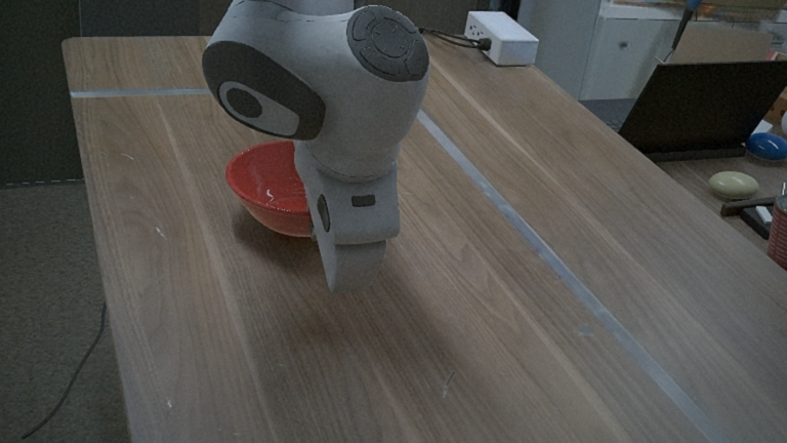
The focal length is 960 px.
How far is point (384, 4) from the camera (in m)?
2.822
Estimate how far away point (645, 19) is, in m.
2.694
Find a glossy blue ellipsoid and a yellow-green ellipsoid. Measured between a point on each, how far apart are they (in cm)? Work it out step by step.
Glossy blue ellipsoid: pixel (757, 143), depth ≈ 167.5 cm
Yellow-green ellipsoid: pixel (742, 189), depth ≈ 151.8 cm
Difference across the image ≈ 12.0 cm
Depth difference = 167.5 - 151.8 = 15.7 cm
Distance = √(difference across the image² + depth difference²) = √(12.0² + 15.7²) = 19.8 cm
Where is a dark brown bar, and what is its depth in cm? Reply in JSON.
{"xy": [729, 207], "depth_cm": 147.3}
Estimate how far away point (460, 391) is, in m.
0.842
